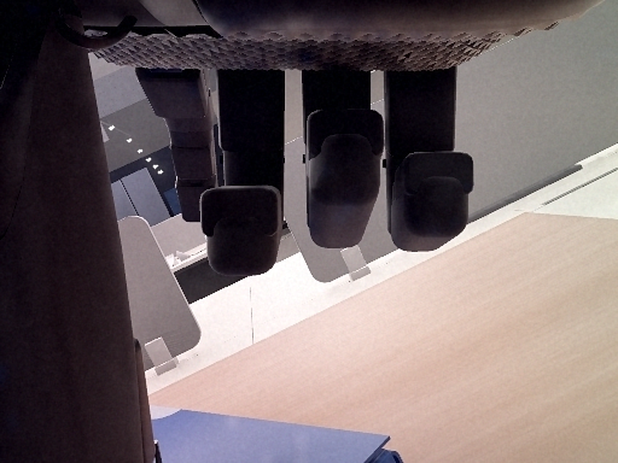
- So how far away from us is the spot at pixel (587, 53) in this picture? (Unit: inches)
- 46.9 in
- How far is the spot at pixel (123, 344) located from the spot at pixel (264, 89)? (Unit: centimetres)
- 7.9 cm
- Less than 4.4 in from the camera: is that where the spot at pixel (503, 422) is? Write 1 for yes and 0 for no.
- 0
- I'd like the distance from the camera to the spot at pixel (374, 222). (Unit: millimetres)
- 1165 mm
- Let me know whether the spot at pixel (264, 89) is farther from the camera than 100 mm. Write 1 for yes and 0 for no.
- 1
